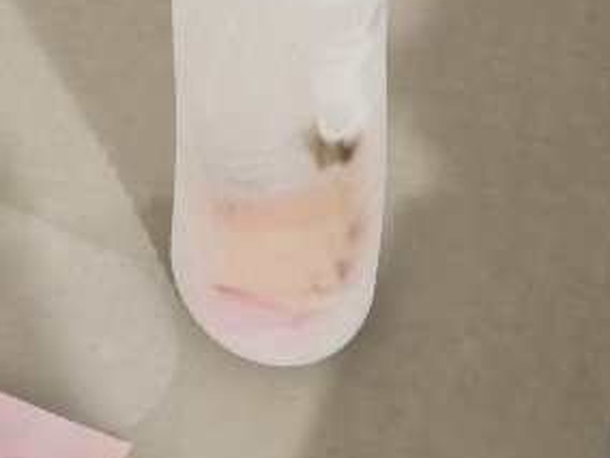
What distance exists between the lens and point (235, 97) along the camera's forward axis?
31.8 centimetres

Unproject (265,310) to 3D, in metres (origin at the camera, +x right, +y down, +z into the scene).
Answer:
(-0.009, 0.019, 0.381)

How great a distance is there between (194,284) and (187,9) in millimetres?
100

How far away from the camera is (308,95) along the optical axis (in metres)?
0.313

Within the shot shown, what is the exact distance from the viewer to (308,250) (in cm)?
36.0

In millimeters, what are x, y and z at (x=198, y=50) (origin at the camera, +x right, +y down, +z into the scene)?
(-21, -35, 316)

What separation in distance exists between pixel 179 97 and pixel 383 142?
0.046 meters

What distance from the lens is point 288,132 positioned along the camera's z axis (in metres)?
0.322

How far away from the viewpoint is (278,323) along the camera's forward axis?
38.5 cm

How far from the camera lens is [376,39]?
1.043 ft

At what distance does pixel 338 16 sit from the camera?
0.298 meters

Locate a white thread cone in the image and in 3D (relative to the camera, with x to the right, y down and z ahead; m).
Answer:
(282,87), at (-0.004, -0.027, 0.311)

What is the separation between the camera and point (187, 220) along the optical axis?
0.378m
